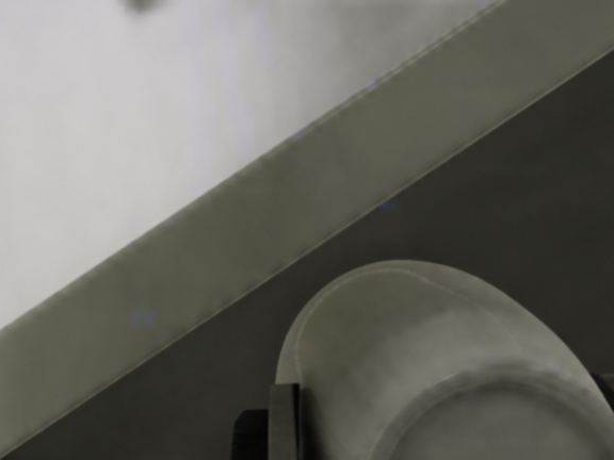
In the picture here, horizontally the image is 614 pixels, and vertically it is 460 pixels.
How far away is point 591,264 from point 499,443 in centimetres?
15.4

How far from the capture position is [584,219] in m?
0.258

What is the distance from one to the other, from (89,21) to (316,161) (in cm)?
11.5

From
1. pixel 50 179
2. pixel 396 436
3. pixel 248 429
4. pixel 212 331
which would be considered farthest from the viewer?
pixel 212 331

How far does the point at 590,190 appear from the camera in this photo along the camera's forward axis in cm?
25.8

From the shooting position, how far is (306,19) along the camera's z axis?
213 mm

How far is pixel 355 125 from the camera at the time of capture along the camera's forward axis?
0.126 m

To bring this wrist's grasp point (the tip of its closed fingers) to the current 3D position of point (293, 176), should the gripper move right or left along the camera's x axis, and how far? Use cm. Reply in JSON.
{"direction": "left", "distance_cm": 3.0}

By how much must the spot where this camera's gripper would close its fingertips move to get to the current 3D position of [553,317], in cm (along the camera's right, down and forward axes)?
(5.5, -1.0, 8.9)

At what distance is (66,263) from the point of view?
209mm

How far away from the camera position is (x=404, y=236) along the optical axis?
25.7cm

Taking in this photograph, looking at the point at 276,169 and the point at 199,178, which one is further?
the point at 199,178

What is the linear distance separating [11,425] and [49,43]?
0.122 meters

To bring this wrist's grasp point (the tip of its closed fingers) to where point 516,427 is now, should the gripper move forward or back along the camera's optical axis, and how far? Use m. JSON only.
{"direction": "back", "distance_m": 0.048}

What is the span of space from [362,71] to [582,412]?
0.121 metres

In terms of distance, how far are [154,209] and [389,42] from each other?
0.080 metres

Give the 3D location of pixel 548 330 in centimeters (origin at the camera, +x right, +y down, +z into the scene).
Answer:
(4.6, 1.9, 14.7)

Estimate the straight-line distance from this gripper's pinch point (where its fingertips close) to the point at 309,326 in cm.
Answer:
3.5

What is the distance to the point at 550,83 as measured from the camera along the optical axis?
0.417ft

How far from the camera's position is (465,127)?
12.7cm

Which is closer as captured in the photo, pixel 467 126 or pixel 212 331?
pixel 467 126

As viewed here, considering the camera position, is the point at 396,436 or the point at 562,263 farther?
the point at 562,263

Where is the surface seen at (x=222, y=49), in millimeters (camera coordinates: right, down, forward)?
(-24, -50, 212)

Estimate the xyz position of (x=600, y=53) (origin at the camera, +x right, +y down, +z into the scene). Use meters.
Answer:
(0.049, -0.029, 0.127)

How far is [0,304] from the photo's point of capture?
0.684 ft

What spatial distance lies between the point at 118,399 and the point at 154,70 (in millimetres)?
112

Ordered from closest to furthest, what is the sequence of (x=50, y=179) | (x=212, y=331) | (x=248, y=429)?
(x=248, y=429)
(x=50, y=179)
(x=212, y=331)
